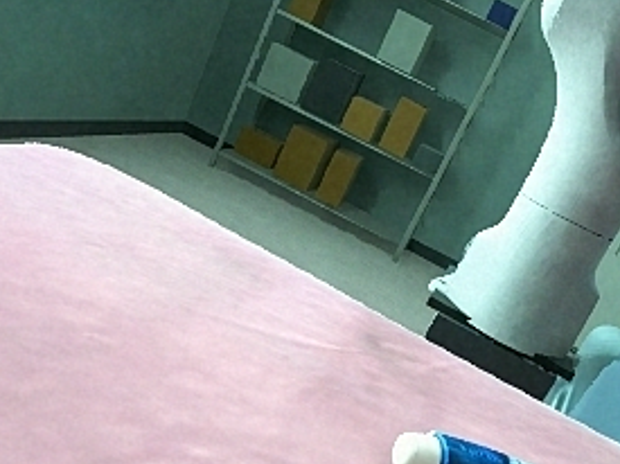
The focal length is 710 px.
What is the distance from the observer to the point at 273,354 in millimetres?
465

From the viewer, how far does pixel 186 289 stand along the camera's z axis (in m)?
0.505

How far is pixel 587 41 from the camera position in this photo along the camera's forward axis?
67.9cm

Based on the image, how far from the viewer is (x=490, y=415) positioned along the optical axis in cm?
52.6

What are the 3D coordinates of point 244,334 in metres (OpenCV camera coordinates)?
(-0.044, 0.070, 0.476)

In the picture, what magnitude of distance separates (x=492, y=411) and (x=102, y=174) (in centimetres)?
40.4

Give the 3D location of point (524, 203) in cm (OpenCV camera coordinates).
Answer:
(22.3, -2.8, 72.9)

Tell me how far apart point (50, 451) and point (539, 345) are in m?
0.549

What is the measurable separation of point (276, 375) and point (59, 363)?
13.5 centimetres

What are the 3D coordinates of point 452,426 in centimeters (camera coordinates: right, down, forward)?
(9.9, 13.6, 47.7)

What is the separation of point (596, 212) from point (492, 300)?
0.134m

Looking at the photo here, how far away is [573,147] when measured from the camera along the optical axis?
69.3cm

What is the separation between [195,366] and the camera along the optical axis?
407mm

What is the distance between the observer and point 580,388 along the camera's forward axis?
84.4 centimetres

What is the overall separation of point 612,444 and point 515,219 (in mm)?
253

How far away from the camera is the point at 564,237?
0.697m

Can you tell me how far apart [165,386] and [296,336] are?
15.1 cm

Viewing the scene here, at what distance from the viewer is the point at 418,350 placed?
593 mm
